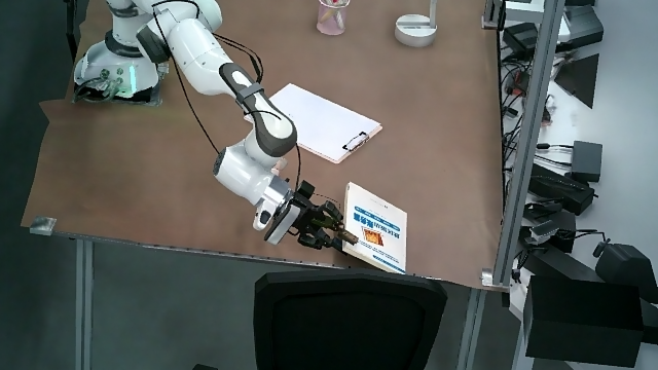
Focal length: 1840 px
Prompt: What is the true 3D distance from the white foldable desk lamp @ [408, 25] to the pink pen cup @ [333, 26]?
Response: 0.22 m

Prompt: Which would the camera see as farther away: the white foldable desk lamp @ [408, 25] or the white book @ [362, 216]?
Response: the white foldable desk lamp

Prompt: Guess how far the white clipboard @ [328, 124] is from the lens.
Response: 4.89 m

